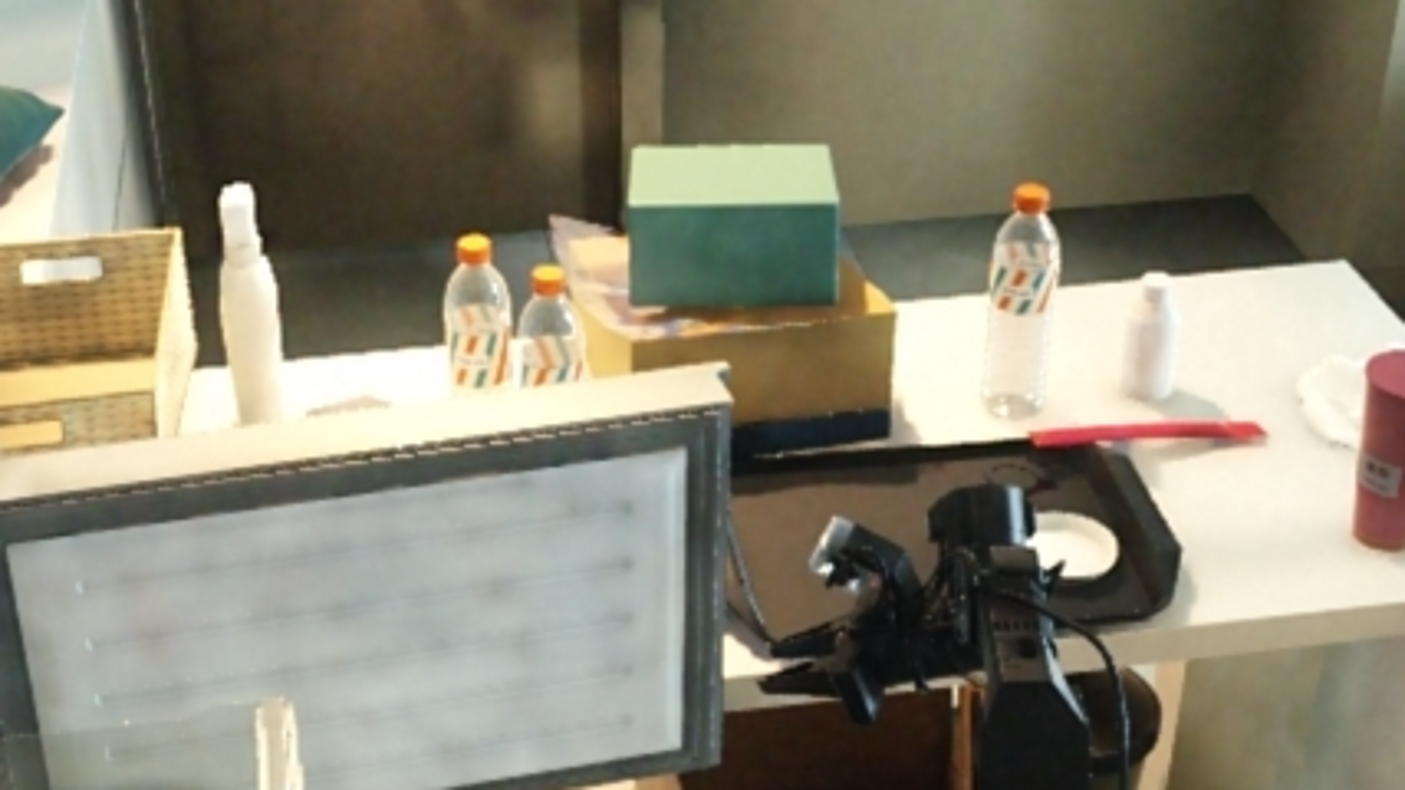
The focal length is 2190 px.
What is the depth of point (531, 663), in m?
1.739
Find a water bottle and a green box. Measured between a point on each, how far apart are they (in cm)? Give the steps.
Water bottle: at (537, 343), depth ≈ 207.6 cm
Green box: at (682, 228), depth ≈ 212.6 cm
Difference in the image plane ≈ 18.0 cm
Depth difference = 212.6 - 207.6 = 5.0 cm
Total distance = sqrt(difference in the image plane^2 + depth difference^2) = sqrt(18.0^2 + 5.0^2) = 18.7 cm
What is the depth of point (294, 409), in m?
2.270
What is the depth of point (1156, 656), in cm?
194.6
